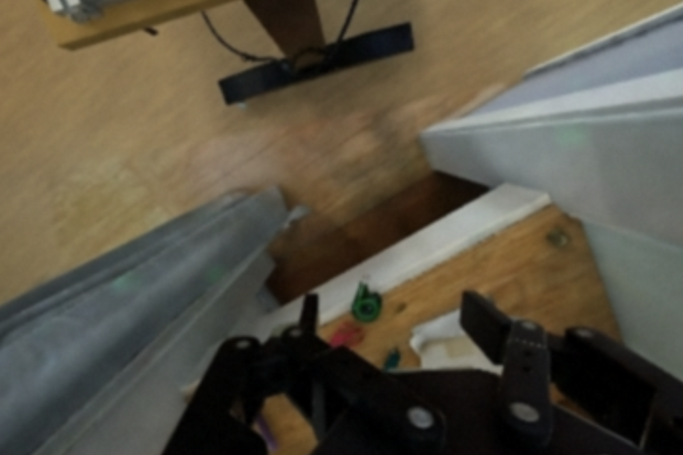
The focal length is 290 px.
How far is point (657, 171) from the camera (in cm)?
26.1
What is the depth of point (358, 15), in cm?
96.6
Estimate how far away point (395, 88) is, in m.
1.037
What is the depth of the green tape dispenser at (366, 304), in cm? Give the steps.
True size: about 8.1 cm
Edge pixels: (366, 273), (366, 322)
Size in the image = 322 - 273 = 49 px
Distance = focal length * true size / size in the image = 290 * 8.1 / 49 = 47.9 cm
